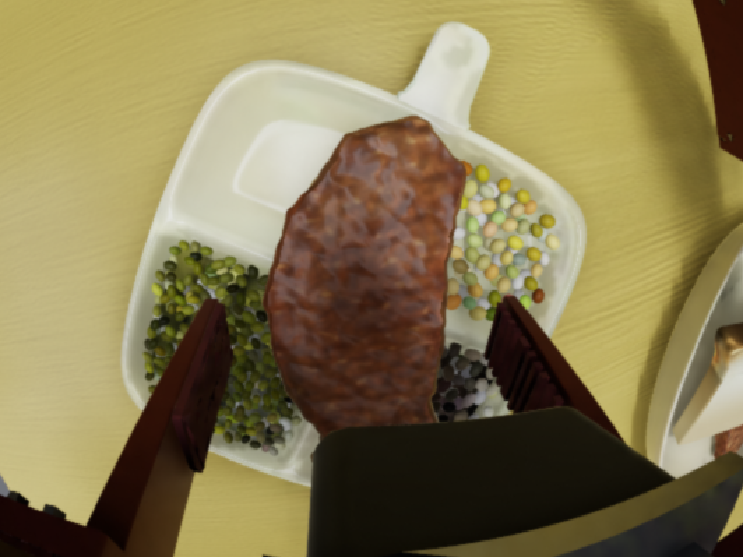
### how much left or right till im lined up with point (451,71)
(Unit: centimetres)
right: 3.4 cm

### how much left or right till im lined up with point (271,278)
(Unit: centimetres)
left: 2.9 cm

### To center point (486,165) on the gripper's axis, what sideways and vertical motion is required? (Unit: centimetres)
right: 5.1 cm / up: 3.9 cm

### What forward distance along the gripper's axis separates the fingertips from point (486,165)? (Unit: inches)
2.0 in

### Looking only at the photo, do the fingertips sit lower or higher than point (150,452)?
higher

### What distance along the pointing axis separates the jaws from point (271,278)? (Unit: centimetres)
1.9 cm

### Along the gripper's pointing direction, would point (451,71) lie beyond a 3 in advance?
no

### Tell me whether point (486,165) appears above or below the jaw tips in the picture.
above

